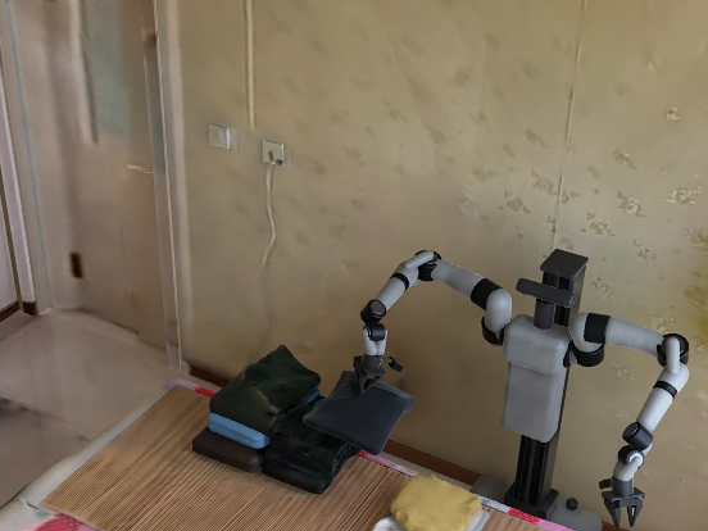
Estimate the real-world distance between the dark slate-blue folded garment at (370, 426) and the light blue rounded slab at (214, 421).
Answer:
Around 1.9 ft
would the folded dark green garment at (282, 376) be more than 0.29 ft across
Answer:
Yes
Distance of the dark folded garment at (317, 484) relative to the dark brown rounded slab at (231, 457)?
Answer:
Around 1.0 ft
